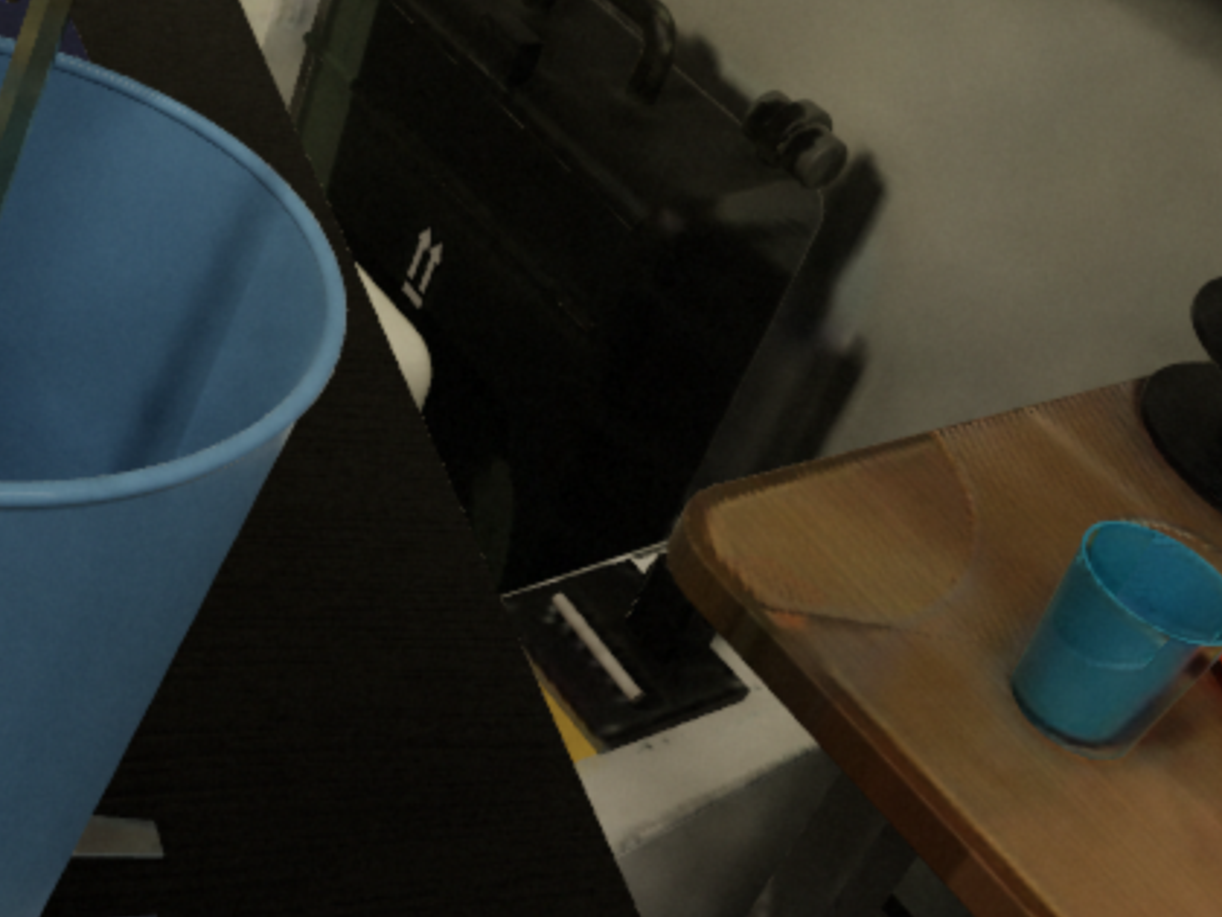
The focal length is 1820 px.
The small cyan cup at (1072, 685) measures 7 cm across.
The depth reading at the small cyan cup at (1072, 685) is 82 cm.
